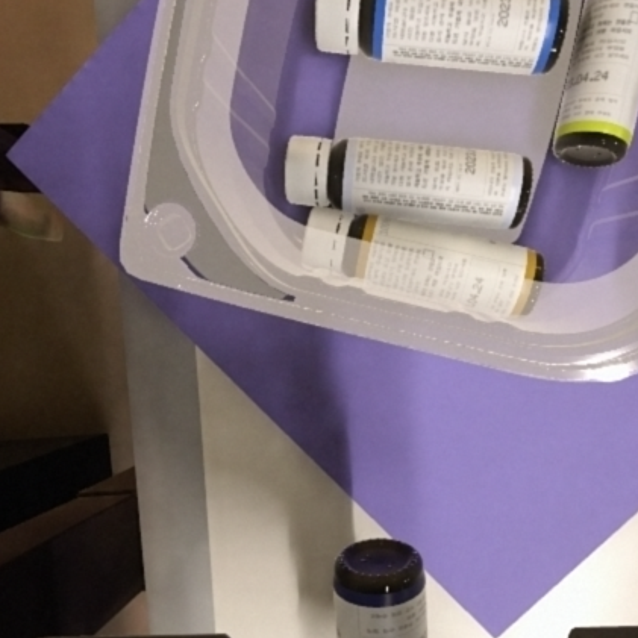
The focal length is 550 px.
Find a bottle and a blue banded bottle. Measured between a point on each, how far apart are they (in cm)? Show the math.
Bottle: pixel (352, 179), depth: about 17.5 cm
Blue banded bottle: pixel (396, 29), depth: about 17.2 cm
Difference in the image plane: about 4.8 cm
Depth difference = 17.5 - 17.2 = 0.3 cm
Total distance = sqrt(difference in the image plane^2 + depth difference^2) = sqrt(4.8^2 + 0.3^2) = 4.8 cm
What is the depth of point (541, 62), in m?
0.18
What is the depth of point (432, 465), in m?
0.21
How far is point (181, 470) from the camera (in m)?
0.22
